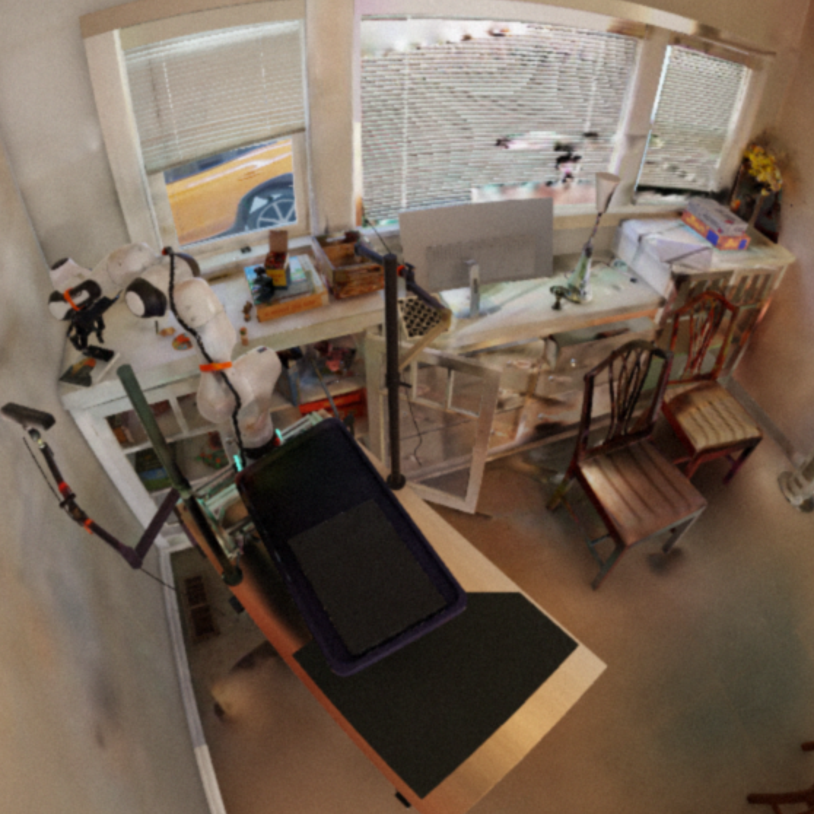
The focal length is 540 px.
What distance is the black rectangular slab at x=323, y=467 from the camera at? I need it in centimetres. Round it. Write numbers in words.
one hundred thirty-seven centimetres
What distance is the monitor from the camera at? I need it in centimetres. Round it. Write numbers in words.
two hundred three centimetres
What distance is the chair at x=597, y=461 from the camera at? I need it in centimetres. Round it. Write numbers in words.
two hundred twenty-three centimetres
What distance is the dark rectangular slab at x=352, y=569 from the camera at? I need it in centimetres. Round it. Write numbers in words.
one hundred eighteen centimetres
Distance between the chair at x=597, y=461 and the monitor at x=457, y=267 please
I need it in centimetres. Round it. Write numbers in words.
one hundred centimetres
What's the straight distance from the dark rectangular slab at x=352, y=569 over to the black rectangular slab at x=323, y=467? I need it in centimetres. Round it. Write numbers in words.
thirty-two centimetres
